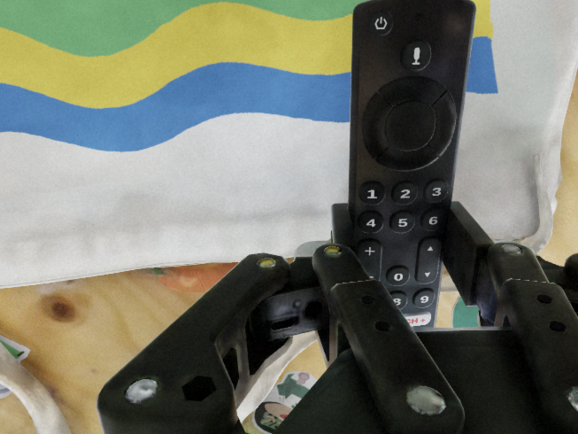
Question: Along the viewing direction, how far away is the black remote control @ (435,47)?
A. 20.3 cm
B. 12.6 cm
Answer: B. 12.6 cm

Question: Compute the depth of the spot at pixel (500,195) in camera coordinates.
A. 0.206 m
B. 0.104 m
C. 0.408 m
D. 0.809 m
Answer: A. 0.206 m

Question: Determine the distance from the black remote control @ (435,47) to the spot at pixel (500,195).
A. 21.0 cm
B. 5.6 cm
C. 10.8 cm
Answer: C. 10.8 cm

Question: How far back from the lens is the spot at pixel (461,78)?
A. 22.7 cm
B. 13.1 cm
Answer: B. 13.1 cm

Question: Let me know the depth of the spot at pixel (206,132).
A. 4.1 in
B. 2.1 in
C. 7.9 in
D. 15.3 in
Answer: C. 7.9 in

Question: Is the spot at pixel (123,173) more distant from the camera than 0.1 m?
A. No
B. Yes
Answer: B. Yes

